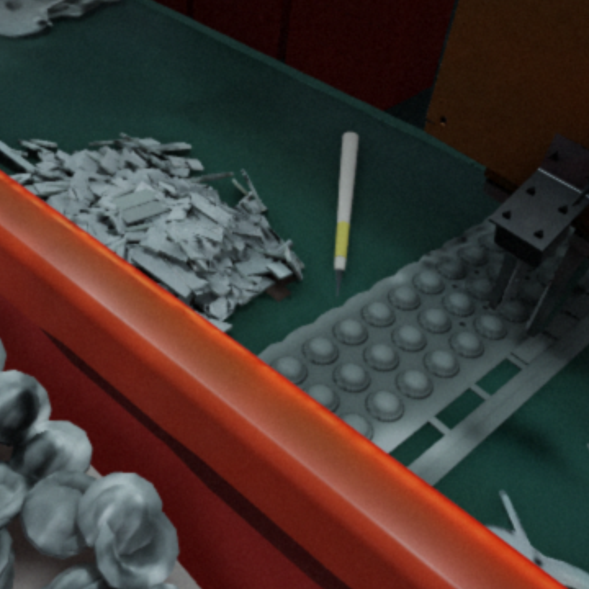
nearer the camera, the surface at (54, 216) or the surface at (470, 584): surface at (470, 584)
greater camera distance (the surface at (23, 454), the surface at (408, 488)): surface at (23, 454)
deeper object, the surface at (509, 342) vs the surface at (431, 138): surface at (431, 138)
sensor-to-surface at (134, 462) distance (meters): 0.18
